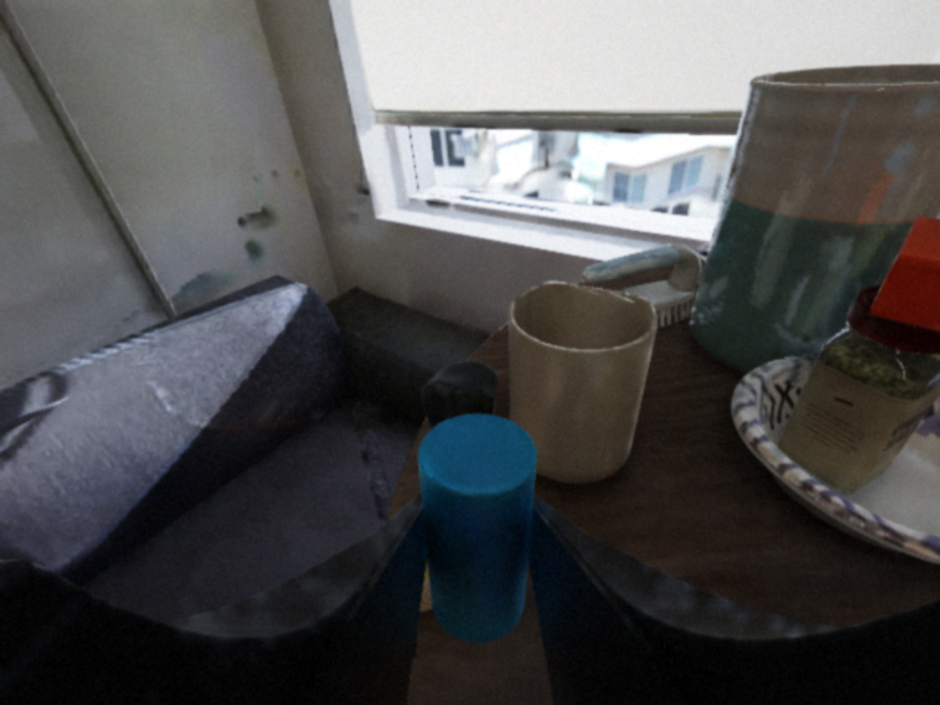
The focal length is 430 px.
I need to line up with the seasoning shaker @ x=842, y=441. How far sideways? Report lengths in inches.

right: 7.8 inches

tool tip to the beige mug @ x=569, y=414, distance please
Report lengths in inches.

4.6 inches

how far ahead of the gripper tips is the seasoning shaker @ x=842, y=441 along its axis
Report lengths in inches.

3.3 inches

